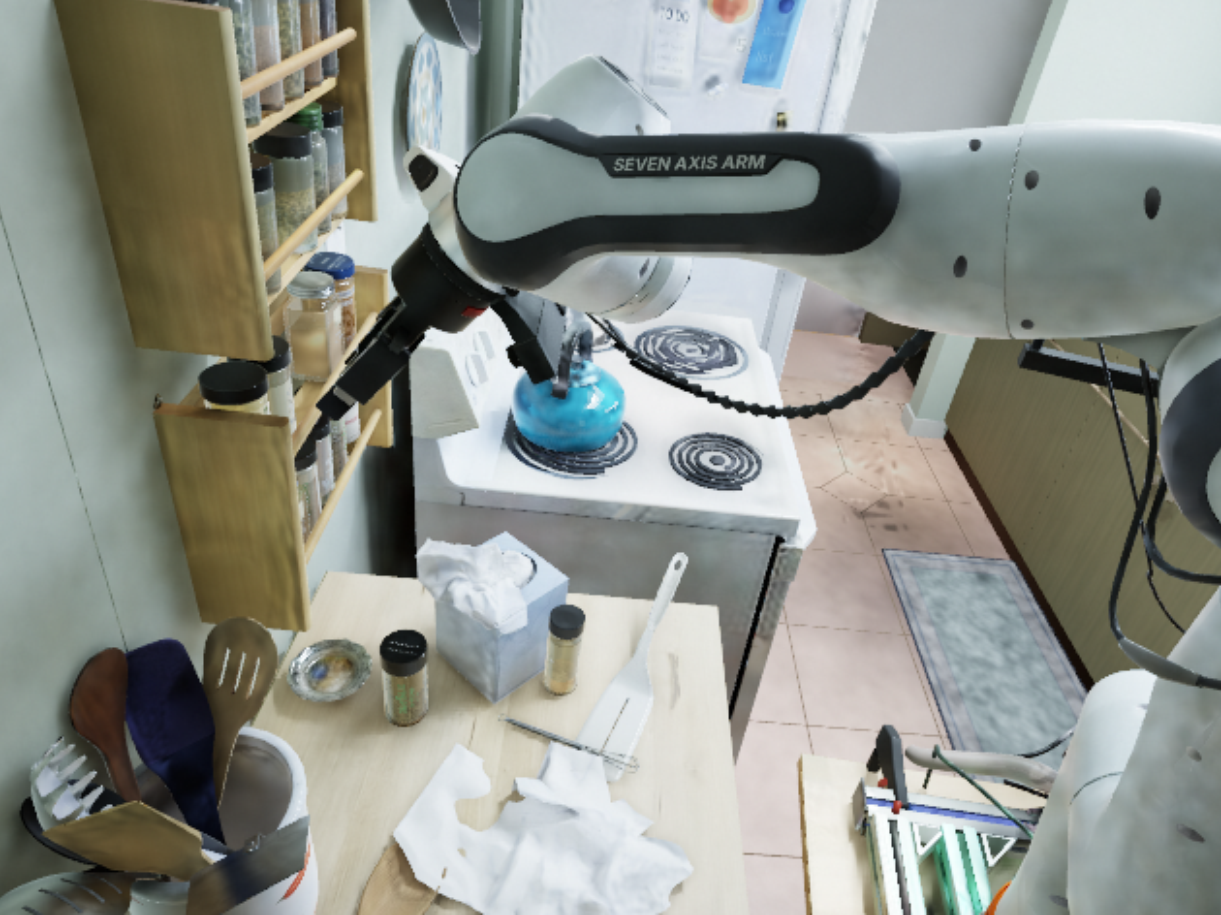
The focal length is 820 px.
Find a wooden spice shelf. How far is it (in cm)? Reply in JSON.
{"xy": [152, 70], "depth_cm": 49.9}
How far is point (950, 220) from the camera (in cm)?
40.0
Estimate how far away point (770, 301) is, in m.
2.013
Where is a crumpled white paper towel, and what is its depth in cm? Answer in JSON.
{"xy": [547, 846], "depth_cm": 81.9}
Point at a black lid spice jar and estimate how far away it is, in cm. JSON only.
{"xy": [561, 679], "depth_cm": 96.6}
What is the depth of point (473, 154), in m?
0.470
